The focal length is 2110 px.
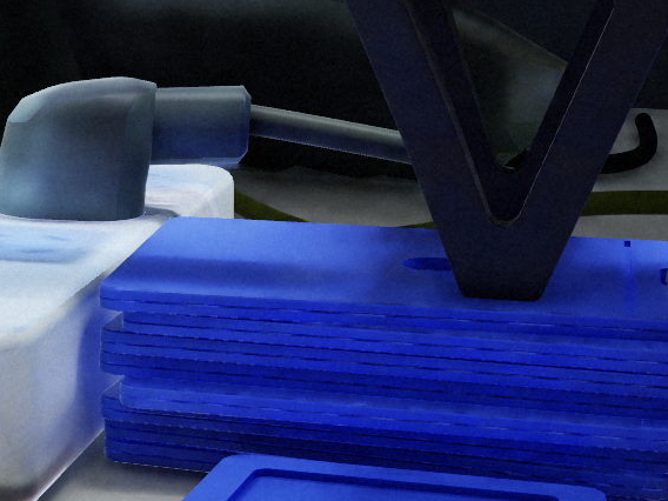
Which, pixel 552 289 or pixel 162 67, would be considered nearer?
pixel 552 289

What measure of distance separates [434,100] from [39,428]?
3.56 inches

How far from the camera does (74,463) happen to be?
40.4 cm

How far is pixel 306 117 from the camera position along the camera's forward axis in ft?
1.544

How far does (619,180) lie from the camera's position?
2.433 feet

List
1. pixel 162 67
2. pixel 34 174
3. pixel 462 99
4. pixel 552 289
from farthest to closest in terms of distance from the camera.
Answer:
pixel 162 67 → pixel 34 174 → pixel 462 99 → pixel 552 289

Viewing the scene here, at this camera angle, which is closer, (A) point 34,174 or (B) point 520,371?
(B) point 520,371

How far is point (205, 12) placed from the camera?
676 millimetres

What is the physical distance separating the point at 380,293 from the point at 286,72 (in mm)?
306

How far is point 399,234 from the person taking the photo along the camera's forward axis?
44.1cm

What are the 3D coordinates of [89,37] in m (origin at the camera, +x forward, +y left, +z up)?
(0.704, 0.081, 0.071)

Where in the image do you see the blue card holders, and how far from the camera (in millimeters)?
[634, 294], 393 millimeters

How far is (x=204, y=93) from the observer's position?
47.0 cm

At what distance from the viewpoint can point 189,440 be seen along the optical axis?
399 millimetres

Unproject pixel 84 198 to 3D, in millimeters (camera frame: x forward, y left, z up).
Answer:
(459, 54, 11)

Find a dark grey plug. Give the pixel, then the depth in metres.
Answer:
[100, 124], 0.460 metres

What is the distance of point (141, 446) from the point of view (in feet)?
1.316

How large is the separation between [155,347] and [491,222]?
66 mm

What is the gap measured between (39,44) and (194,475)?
0.344 metres
